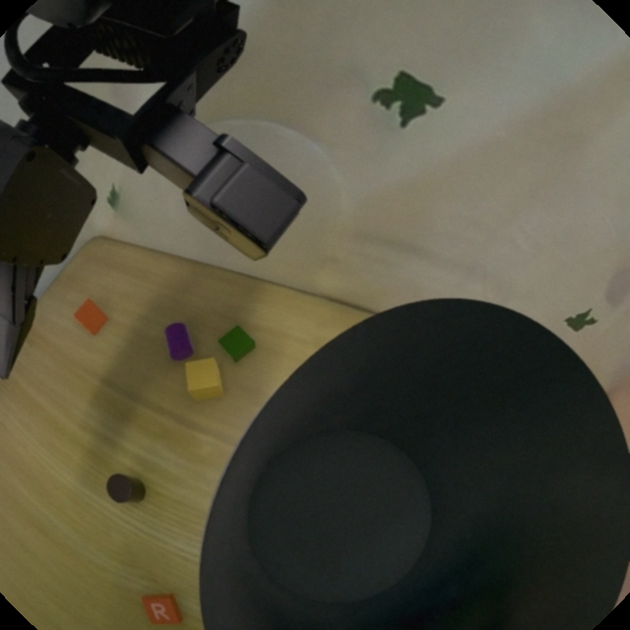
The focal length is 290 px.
Seen from the camera, the green cube block at x=229, y=341 lies at a depth of 0.303 m.
The camera's distance to the dark round block at x=119, y=492 comes out to 0.177 m.
Relative to the camera, the purple round block at x=181, y=344 sits at a depth of 0.278 m.
The z-distance from the camera to the red orange letter block at x=167, y=606 is 0.136 m.
Of the surface at x=159, y=76 and the surface at x=495, y=251, the shallower in depth is the surface at x=159, y=76.
